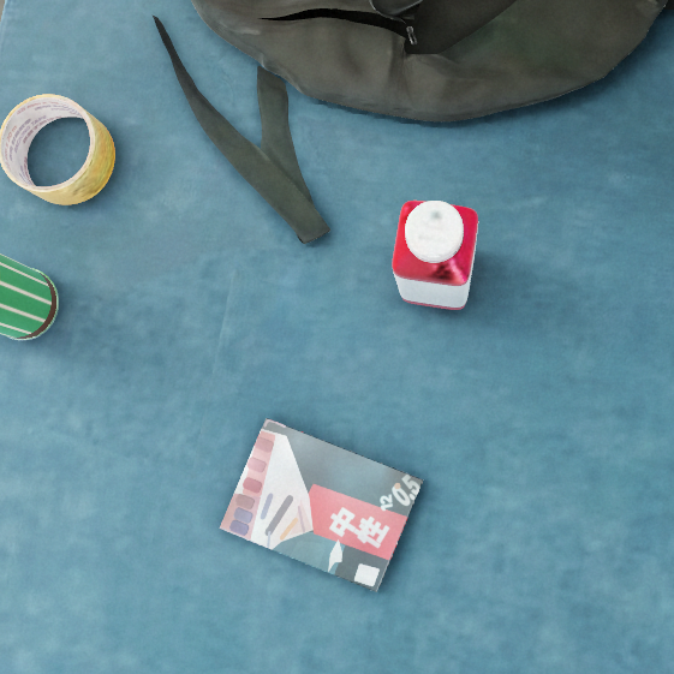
I need the actual distance from the dark backpack at pixel x=318, y=1 to the green cylindrical can at pixel x=23, y=290, not the on-screen one. Give it in cm. No need to be exact. Just the number.
34
What distance is the surface at x=376, y=461 from the camera at? Give it in cm. No need to be exact. Just the number.
85
For this image, is the yellow tape roll at pixel x=34, y=111 less than 200 cm away from the camera?
Yes.
what is distance of the dark backpack at pixel x=318, y=1 to the camera
Give it in cm. No need to be exact. Just the number.
85
i need the depth for the green cylindrical can at pixel x=23, y=290
Give it in cm. No need to be exact. Just the number.
83
